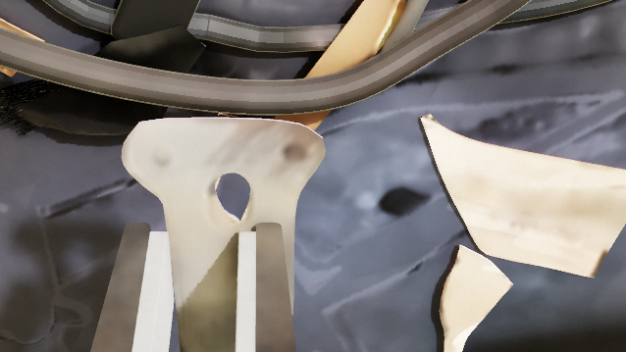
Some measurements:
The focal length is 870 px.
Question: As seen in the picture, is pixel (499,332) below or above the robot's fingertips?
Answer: Below.

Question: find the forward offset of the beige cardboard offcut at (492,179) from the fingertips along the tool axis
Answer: 7.6 centimetres.

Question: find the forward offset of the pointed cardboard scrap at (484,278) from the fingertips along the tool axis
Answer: 7.0 centimetres.

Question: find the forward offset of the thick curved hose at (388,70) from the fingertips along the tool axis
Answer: 5.8 centimetres.

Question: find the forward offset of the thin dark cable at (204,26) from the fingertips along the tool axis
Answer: 7.8 centimetres.

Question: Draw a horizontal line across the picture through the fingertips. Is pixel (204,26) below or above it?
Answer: Above.

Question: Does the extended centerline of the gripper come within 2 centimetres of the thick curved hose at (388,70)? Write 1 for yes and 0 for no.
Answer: 0

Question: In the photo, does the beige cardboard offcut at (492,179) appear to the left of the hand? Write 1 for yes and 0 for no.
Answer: 0

